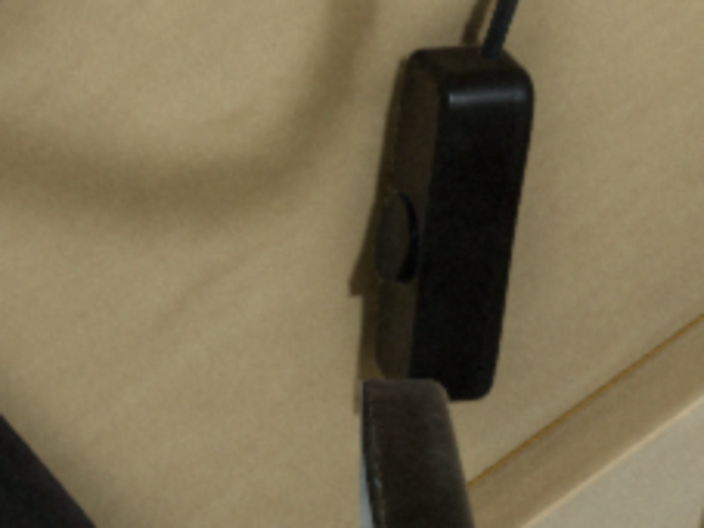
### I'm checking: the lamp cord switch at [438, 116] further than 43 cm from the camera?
No

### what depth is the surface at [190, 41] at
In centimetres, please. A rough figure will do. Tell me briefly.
It's roughly 33 cm from the lens.

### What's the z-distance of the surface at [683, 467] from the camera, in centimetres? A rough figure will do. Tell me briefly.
38 cm.

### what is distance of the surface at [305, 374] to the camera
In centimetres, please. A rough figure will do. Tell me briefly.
The camera is 37 cm from the surface at [305, 374].

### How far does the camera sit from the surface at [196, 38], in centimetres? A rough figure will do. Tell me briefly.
It's 33 cm away.

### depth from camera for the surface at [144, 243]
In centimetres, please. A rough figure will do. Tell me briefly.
It's about 34 cm away.

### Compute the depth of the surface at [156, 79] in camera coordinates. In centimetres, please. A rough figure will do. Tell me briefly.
Roughly 33 cm from the viewpoint.

